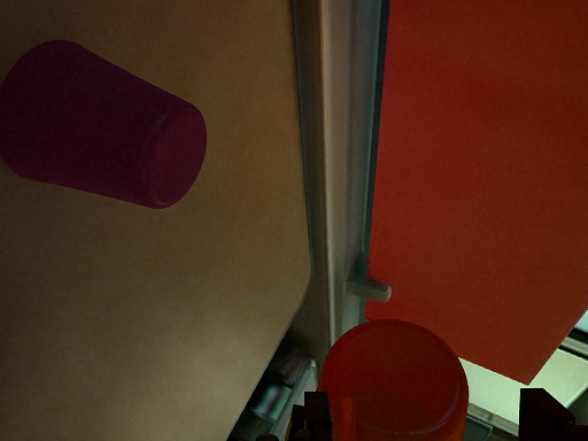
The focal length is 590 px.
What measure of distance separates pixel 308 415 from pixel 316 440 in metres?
0.014

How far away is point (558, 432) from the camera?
6.45 inches

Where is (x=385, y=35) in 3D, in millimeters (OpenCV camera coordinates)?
(120, -244, 781)

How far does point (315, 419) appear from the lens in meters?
0.167

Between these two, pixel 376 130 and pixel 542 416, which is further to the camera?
pixel 376 130

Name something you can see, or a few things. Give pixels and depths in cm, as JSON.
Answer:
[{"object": "purple cup", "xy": [71, 128], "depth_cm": 27.3}]

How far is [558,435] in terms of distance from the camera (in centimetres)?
16.4

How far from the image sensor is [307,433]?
0.161 metres

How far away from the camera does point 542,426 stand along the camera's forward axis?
0.173 metres

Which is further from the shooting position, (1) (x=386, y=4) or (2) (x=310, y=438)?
(1) (x=386, y=4)

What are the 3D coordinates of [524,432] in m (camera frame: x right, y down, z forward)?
(0.072, 0.066, 0.186)

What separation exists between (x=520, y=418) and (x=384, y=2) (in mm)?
631

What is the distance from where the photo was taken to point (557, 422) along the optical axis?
0.167 m

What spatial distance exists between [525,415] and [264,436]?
0.274 ft

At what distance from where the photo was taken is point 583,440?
0.156 metres

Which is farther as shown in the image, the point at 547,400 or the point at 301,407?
the point at 301,407

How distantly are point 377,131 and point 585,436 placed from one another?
0.802 m

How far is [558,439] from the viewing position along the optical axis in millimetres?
164
